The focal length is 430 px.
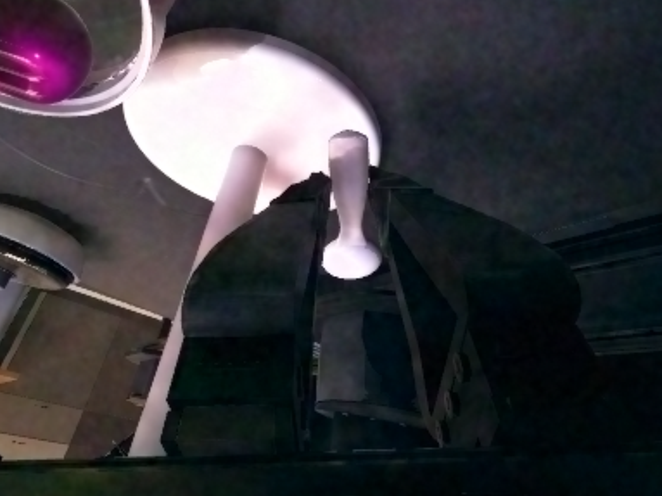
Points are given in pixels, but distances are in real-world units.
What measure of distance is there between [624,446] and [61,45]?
0.164m

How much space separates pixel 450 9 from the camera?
15.0 cm

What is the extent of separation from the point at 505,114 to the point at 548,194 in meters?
0.072

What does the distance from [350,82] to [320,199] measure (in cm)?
8.6

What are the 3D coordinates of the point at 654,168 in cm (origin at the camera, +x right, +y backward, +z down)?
(16.1, -21.5, -4.3)

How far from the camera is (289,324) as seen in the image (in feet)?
0.247

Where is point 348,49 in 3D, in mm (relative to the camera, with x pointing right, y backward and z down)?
(7, -171, -87)

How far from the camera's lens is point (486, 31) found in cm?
15.7

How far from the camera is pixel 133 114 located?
209 millimetres

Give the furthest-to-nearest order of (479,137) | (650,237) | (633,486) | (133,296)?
(133,296) > (650,237) > (479,137) > (633,486)

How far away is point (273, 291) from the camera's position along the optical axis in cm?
7.5

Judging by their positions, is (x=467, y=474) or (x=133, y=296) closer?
(x=467, y=474)

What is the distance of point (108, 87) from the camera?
0.138 meters

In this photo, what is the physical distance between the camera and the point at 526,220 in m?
0.272

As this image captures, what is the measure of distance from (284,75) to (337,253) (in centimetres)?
8.1

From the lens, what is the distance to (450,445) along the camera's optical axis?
0.313 feet

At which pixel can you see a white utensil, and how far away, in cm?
[353, 165], 13.5 cm
